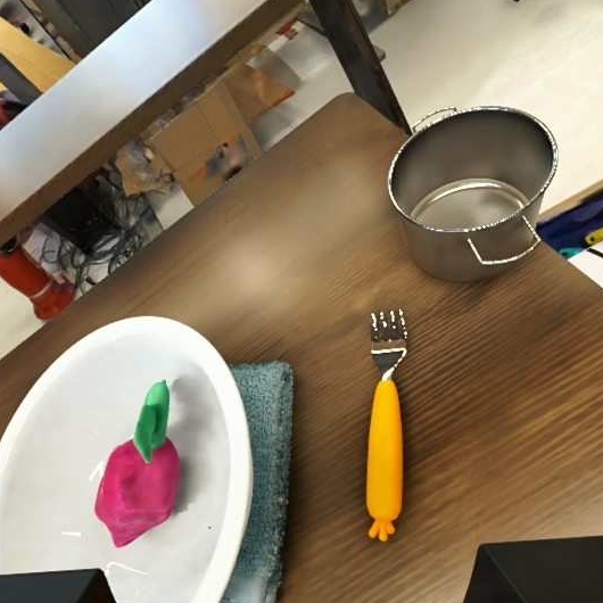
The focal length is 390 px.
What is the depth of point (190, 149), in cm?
132.7
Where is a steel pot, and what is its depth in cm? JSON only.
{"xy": [462, 166], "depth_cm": 29.4}
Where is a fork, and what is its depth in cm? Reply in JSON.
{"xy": [386, 492], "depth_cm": 23.4}
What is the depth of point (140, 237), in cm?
158.5
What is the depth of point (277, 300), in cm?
33.8
